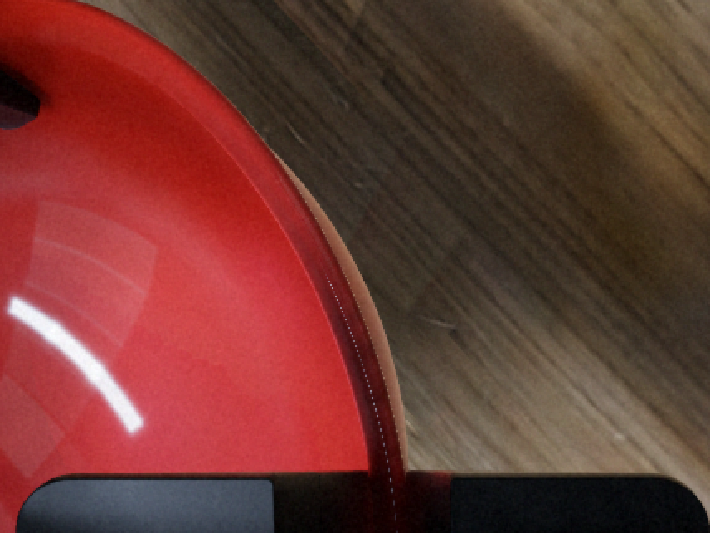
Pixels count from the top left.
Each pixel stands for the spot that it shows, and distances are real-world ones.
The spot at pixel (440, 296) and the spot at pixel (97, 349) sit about 8.7 centimetres from each other.
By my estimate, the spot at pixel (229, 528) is 12.0 centimetres from the camera.
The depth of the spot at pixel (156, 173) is 23.7 centimetres.
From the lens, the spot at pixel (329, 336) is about 22.3 centimetres away.
